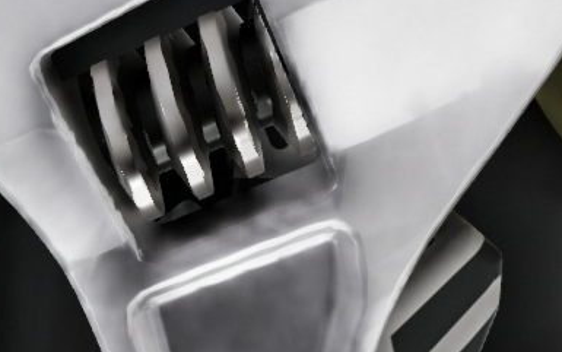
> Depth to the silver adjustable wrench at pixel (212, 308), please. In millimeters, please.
94 mm
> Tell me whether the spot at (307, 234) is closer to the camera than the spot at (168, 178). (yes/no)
Yes
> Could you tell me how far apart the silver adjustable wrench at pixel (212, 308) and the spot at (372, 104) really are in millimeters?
26 mm
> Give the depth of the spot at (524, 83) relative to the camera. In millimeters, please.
87 mm
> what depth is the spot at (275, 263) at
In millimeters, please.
93 mm
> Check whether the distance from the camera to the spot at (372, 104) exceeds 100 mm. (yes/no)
No
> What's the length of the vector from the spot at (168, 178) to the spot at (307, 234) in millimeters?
61 mm
